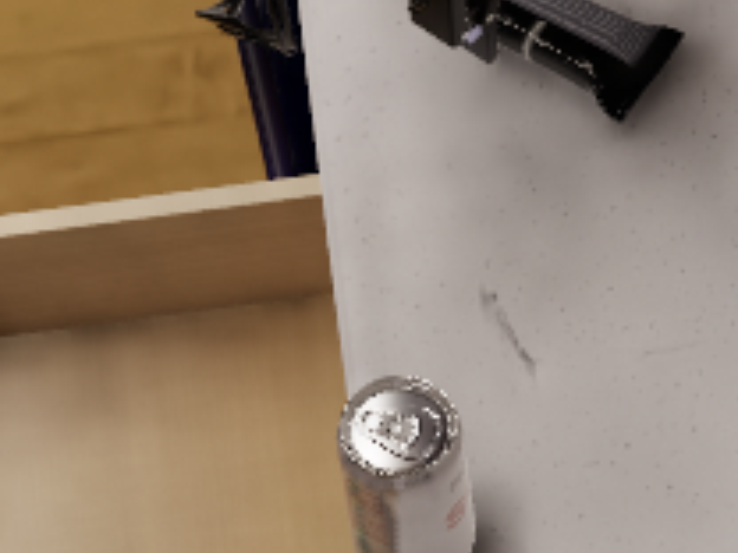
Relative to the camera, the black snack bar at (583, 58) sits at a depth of 4.41 metres.
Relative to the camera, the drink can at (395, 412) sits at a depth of 4.22 metres.
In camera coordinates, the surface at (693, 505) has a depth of 4.30 metres.
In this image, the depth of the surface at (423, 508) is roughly 4.22 metres.
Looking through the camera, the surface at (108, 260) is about 4.51 metres away.
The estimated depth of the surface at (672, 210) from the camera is 4.39 metres.
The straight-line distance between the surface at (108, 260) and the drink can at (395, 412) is 0.33 metres.
